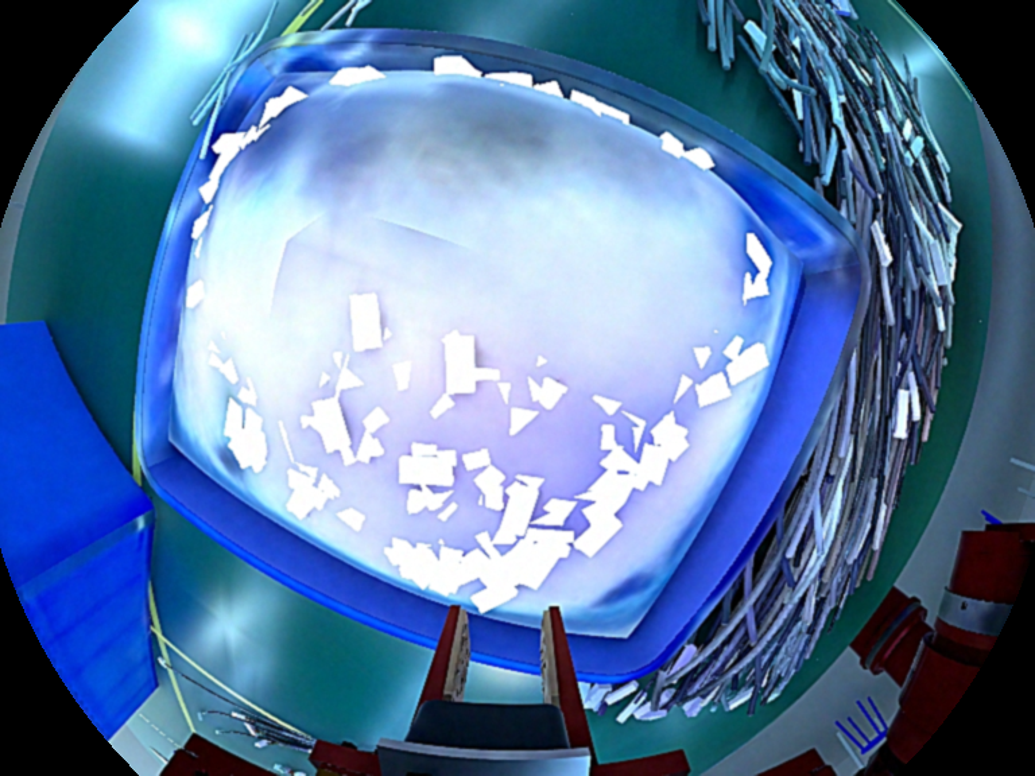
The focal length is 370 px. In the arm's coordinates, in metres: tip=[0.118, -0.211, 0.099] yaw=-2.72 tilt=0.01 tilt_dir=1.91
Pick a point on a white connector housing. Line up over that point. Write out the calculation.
White connector housing: pixel (524, 493)
Going straight down, the gripper lands at: (507, 584)
Offset right in the picture ≈ 0.008 m
Offset up in the picture ≈ 0.047 m
Picture right, in the arm's axes = (cos(yaw), sin(yaw)) = (cos(-2.72), sin(-2.72)) = (-0.912, -0.409)
Picture up, in the arm's axes = (-sin(yaw), cos(yaw)) = (0.409, -0.912)
Move = offset right * picture right + offset up * picture up = 0.008 * (-0.912, -0.409) + 0.047 * (0.409, -0.912) = (0.012, -0.046) m
Target = tip + move = (0.118, -0.211) + (0.012, -0.046) = (0.130, -0.257) m
Distance to move = sqrt(0.012^2 + (-0.046)^2) = 0.048 m
Lined up before the move (within 0.02 m)? 0.048 >= 0.02, so no
